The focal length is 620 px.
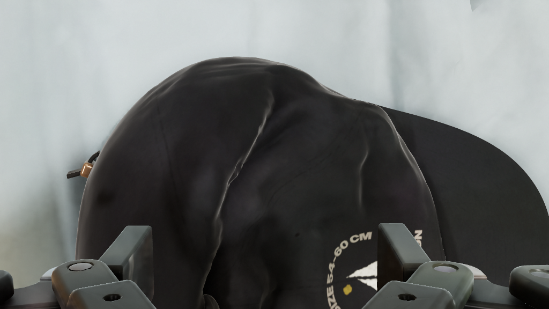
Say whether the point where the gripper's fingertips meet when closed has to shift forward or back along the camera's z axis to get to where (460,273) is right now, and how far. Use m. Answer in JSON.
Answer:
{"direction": "back", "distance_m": 0.056}

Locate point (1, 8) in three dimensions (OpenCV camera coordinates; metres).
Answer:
(-0.133, -0.071, 0.302)

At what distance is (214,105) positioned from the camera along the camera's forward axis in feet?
0.858

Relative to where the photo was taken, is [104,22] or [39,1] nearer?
[39,1]

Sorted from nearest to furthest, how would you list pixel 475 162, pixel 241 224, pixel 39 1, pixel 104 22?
pixel 241 224, pixel 39 1, pixel 104 22, pixel 475 162

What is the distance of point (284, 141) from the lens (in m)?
0.280

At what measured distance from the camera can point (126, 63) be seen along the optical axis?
32.9cm

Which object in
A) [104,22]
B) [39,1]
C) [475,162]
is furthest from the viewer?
[475,162]

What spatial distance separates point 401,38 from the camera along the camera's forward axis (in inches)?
13.87

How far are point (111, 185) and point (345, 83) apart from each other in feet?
0.489

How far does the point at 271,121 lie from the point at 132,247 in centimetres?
13.4

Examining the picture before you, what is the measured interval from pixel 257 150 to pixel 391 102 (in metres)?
0.109

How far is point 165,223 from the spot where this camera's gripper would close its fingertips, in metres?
0.068

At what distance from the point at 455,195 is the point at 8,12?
0.808ft

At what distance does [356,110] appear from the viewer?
0.294 m

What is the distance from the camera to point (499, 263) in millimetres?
333

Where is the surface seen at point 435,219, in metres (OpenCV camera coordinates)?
(0.083, 0.034, 0.321)

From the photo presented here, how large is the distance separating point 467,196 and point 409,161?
0.156 ft

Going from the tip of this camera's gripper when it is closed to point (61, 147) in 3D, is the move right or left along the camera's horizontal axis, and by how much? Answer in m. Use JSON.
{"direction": "left", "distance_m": 0.106}

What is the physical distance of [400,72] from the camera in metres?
0.353

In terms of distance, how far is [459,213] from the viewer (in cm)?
33.1

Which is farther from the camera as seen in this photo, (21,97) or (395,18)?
(395,18)

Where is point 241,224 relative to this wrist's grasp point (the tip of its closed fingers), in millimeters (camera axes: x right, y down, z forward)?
(-12, 0, 78)

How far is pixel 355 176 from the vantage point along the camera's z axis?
0.289 metres

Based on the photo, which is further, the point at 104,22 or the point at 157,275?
the point at 104,22

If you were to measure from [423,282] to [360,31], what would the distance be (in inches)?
9.29

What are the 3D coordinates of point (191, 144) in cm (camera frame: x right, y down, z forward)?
(-3.4, -0.4, 25.3)
